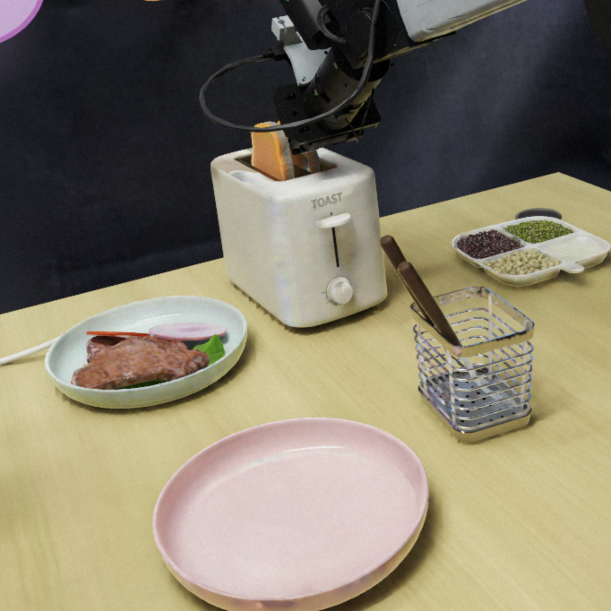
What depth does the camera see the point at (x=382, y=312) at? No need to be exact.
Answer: About 1.02 m.
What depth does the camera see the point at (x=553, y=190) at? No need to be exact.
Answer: About 1.32 m.
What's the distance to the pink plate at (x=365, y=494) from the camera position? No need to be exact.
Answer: About 0.72 m.
